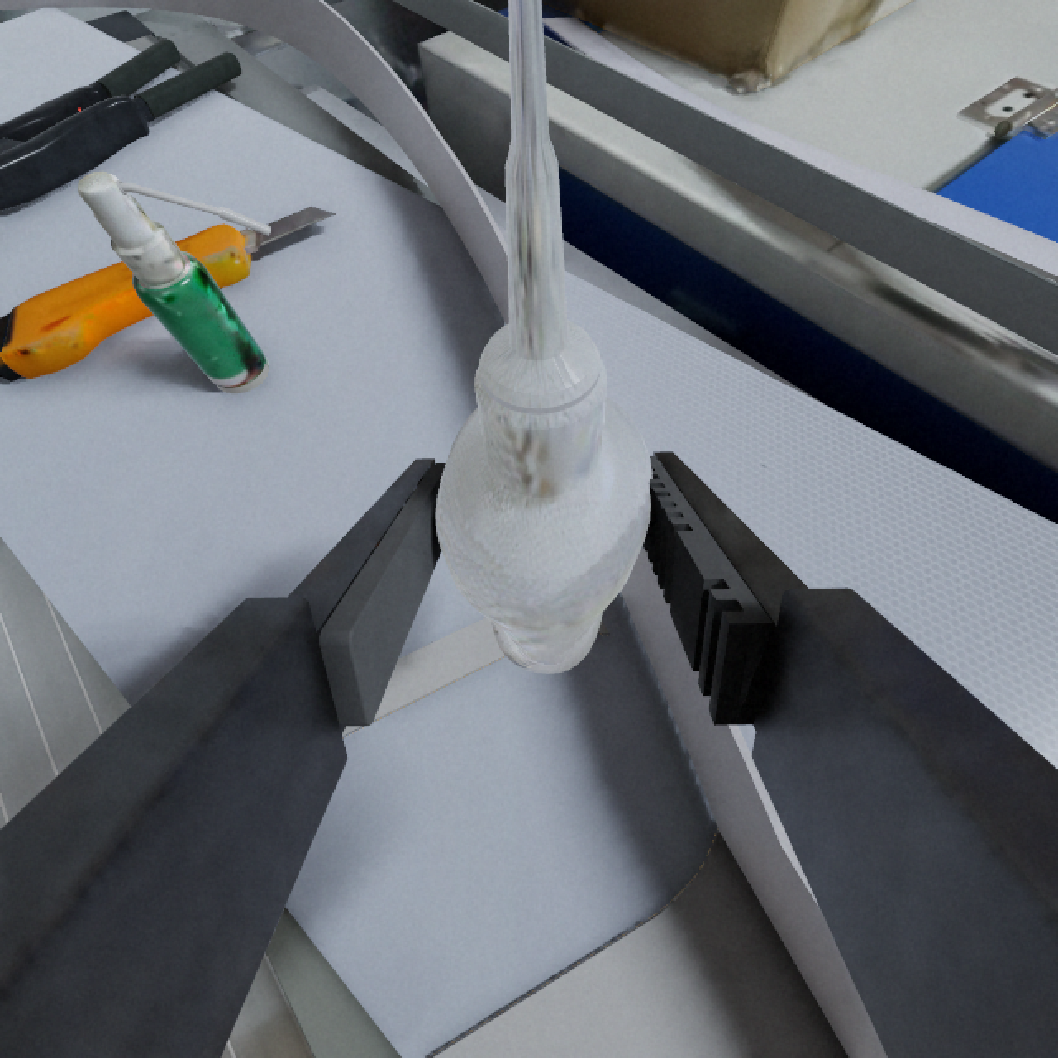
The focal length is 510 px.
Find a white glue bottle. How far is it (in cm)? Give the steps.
Position in the image: (503, 521)
Edges: (436, 518), (649, 518)
Apparent size = 649 - 436 = 213 px
Actual size ≈ 3.2 cm
Distance from the camera = focal length × actual size / apparent size = 510 × 3.2 / 213 = 7.7 cm
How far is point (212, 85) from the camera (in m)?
0.422
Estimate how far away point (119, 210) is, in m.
0.190
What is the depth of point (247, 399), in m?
0.269
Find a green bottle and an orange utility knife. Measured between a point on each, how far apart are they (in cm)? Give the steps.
Green bottle: at (156, 275), depth ≈ 21.0 cm
Orange utility knife: at (52, 324), depth ≈ 27.3 cm
Offset across the image ≈ 10.1 cm
Depth offset = 27.3 - 21.0 = 6.3 cm
Total distance = √(offset across the image² + depth offset²) = √(10.1² + 6.3²) = 11.9 cm
